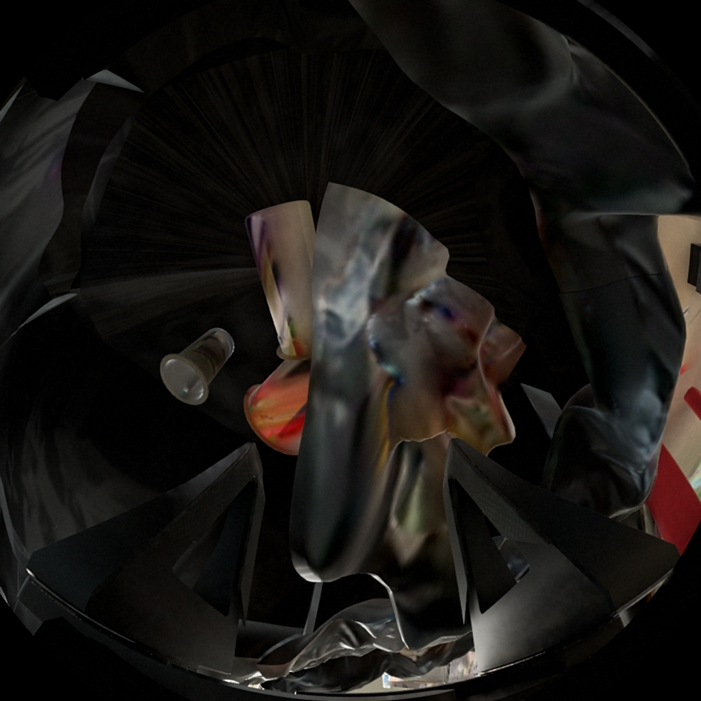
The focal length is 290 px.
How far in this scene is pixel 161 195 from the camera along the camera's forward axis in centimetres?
16.5

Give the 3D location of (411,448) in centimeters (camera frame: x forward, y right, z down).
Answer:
(17.0, 3.7, 6.0)

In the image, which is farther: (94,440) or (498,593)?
(94,440)

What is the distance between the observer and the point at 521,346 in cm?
15.9

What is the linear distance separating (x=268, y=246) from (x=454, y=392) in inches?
4.75

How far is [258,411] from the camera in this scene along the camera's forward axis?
0.598ft

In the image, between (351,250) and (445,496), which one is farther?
(351,250)

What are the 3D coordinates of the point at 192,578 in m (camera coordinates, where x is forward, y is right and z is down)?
(0.141, -0.111, 0.160)

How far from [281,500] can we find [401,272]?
0.700ft

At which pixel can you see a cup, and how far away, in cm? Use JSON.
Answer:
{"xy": [188, 375], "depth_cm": 19.0}

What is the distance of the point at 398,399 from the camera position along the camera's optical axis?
6.39 inches

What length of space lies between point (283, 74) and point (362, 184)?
0.093 metres

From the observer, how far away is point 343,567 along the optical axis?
0.075 metres

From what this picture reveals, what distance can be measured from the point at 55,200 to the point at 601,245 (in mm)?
355

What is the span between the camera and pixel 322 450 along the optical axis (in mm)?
102

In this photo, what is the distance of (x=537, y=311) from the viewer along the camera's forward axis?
0.168m

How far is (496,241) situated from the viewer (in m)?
0.154

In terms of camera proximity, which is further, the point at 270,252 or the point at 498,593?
the point at 270,252
